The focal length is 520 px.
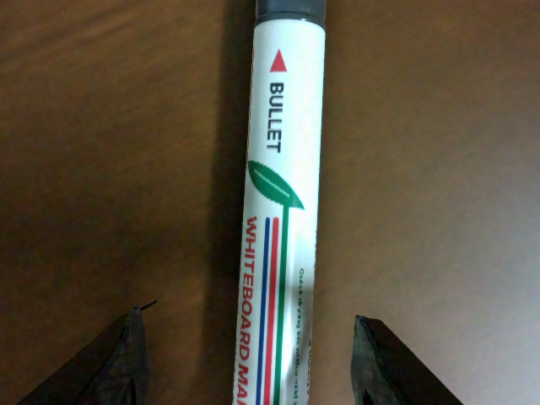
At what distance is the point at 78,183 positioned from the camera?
0.119 metres

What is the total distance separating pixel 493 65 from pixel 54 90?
0.328 ft

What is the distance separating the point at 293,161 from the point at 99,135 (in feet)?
0.153

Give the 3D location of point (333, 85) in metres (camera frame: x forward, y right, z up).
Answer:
(0.119, 0.014, 0.027)

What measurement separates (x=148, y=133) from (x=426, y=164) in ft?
0.208

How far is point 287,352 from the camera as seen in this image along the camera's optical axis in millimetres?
103

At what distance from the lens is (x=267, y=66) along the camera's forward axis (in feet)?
0.345

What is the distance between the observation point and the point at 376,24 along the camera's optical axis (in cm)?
11.9

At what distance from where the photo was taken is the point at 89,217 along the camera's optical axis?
11.9 centimetres

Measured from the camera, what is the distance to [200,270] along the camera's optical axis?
119 mm

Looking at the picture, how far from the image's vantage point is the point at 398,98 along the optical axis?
0.390 ft

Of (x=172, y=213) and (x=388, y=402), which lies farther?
(x=172, y=213)

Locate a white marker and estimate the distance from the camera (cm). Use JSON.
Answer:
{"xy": [285, 303], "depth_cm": 10.3}

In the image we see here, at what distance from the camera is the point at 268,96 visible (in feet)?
0.343

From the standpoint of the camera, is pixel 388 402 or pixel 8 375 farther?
pixel 8 375

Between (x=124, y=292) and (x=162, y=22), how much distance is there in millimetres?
62

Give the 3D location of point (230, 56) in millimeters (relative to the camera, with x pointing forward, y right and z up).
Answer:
(119, -9, 33)
